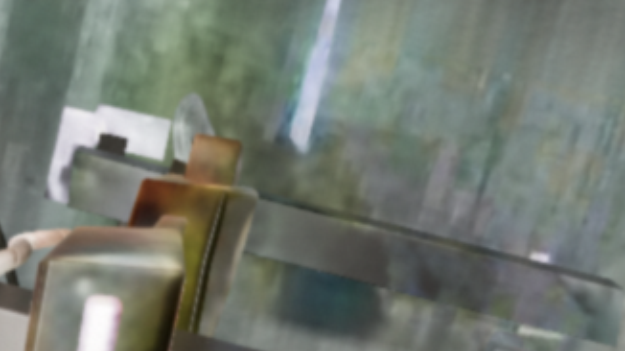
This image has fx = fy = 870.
For this image, is the spot at x=267, y=175 less than 520mm away from the camera? Answer: Nope
From this vantage point, how far off is the spot at x=411, y=54? Answer: About 1003mm
distance camera the spot at x=87, y=114 Answer: About 989mm
Say the depth of the spot at x=71, y=117. Answer: About 988mm
Please give distance of the spot at x=46, y=142 from the spot at x=87, y=114. Answer: About 59mm
Given 2500mm, is the spot at x=399, y=181 nearer the camera than that? Answer: Yep
Please report the distance between the lens and the spot at x=491, y=112. Answer: About 1015mm
Could you estimate how far the spot at x=46, y=142 is from the camera? Answer: About 990mm
